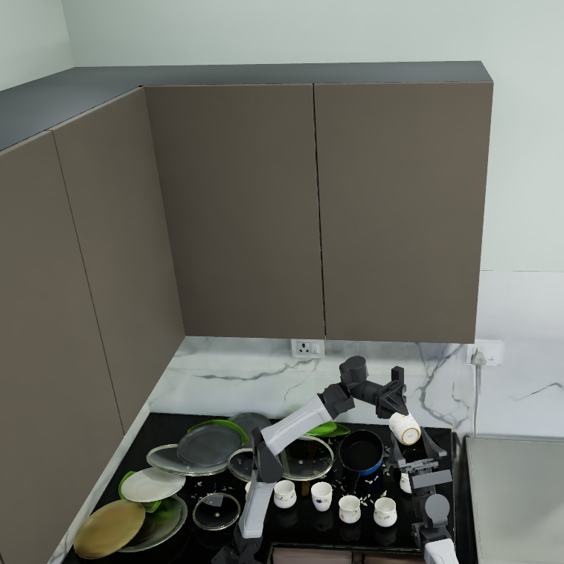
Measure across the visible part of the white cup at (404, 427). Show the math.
Physical span ≈ 8.8 cm
Endpoints: (395, 413), (414, 442)
Span in pixels = √((414 - 395)² + (442 - 413)²) = 35 px
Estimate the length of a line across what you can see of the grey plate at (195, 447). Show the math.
Physical span ≈ 22.6 cm
Endpoints: (177, 452), (241, 439)
Span in pixels = √((241 - 177)² + (452 - 439)²) = 65 px
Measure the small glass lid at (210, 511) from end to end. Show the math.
Physical span ≈ 14.7 cm
Endpoints: (192, 511), (240, 511)
Span in pixels = 240 - 192 = 48 px
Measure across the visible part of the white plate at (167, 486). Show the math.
Physical span ≈ 20.5 cm
Endpoints: (122, 484), (183, 484)
Span in pixels = 183 - 122 = 61 px
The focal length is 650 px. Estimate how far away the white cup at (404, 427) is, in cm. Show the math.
Depth = focal length · physical span / span in pixels = 650 · 8.8 / 35 = 163.4 cm
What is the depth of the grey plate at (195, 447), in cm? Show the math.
Depth = focal length · physical span / span in pixels = 650 · 22.6 / 65 = 226.0 cm
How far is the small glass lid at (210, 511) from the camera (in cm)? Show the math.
Depth = focal length · physical span / span in pixels = 650 · 14.7 / 48 = 199.1 cm
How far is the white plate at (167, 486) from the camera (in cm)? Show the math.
Depth = focal length · physical span / span in pixels = 650 · 20.5 / 61 = 218.4 cm
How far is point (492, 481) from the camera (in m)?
2.17
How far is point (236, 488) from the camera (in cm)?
216.4
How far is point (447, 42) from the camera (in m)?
1.80
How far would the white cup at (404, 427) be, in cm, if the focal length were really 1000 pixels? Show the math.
Depth = focal length · physical span / span in pixels = 1000 · 8.8 / 35 = 251.4 cm
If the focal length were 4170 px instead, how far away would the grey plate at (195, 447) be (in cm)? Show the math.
Depth = focal length · physical span / span in pixels = 4170 · 22.6 / 65 = 1449.9 cm
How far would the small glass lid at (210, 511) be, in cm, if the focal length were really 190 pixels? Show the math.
Depth = focal length · physical span / span in pixels = 190 · 14.7 / 48 = 58.2 cm
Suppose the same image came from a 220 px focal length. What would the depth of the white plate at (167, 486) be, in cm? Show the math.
Depth = focal length · physical span / span in pixels = 220 · 20.5 / 61 = 73.9 cm
